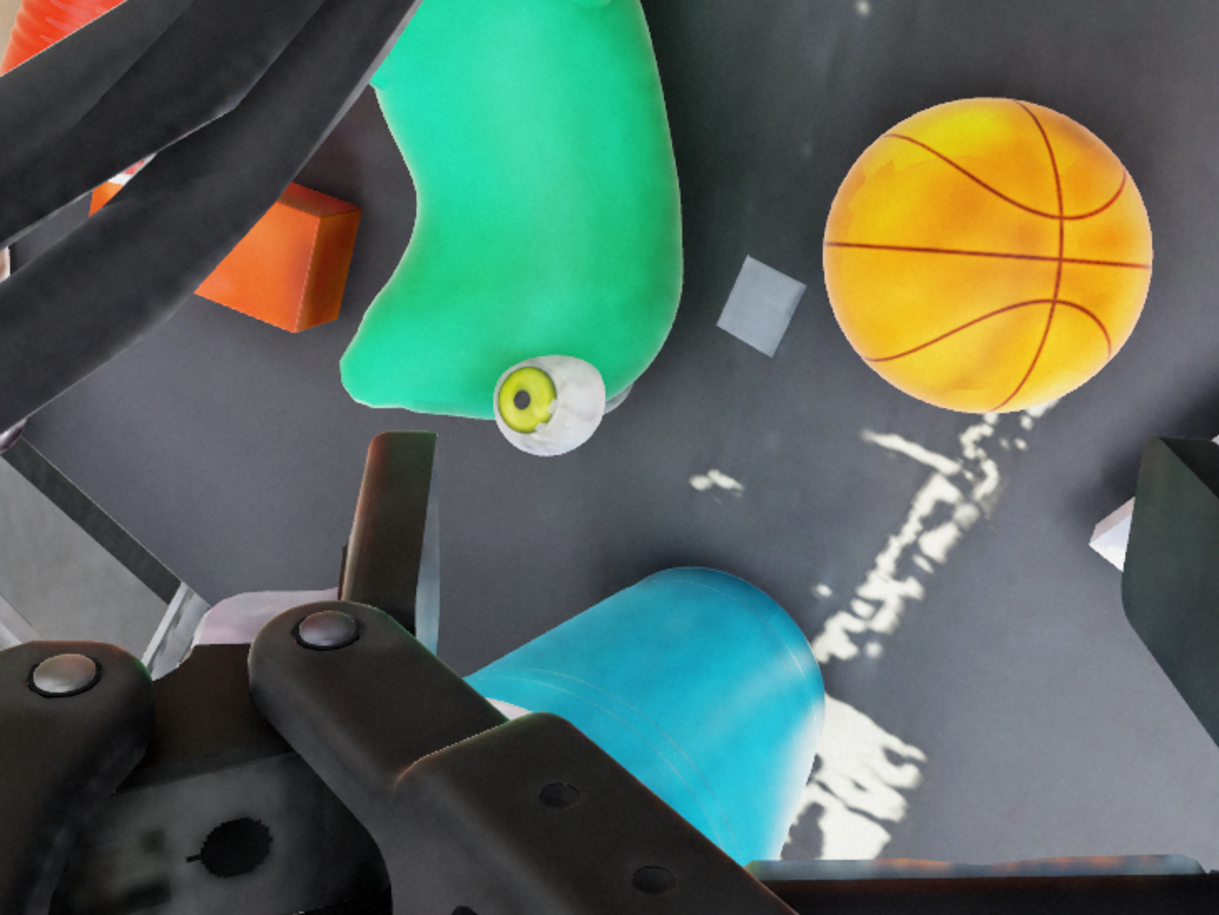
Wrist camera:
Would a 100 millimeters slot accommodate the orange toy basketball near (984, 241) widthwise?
yes
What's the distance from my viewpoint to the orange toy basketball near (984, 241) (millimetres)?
273 millimeters
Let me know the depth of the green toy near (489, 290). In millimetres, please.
322 millimeters
